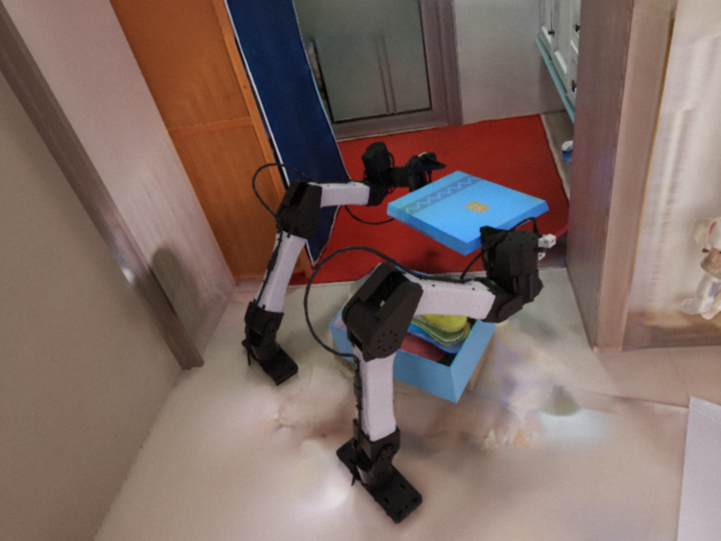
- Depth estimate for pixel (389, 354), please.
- 31.3 in
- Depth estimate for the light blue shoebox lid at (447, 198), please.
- 48.8 in
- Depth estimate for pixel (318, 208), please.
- 48.8 in
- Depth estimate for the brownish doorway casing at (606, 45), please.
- 34.5 in
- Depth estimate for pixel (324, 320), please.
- 56.4 in
